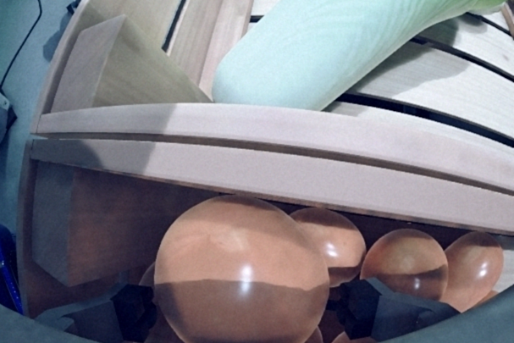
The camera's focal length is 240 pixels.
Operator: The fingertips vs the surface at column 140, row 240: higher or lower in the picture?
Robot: lower
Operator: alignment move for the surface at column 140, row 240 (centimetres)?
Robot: left: 4.3 / up: 2.3
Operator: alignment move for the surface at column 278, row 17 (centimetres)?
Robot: right: 1.6 / up: 12.7
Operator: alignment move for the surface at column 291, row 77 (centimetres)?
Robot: right: 2.1 / up: 9.4
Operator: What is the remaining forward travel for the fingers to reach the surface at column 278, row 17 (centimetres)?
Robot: 1.7
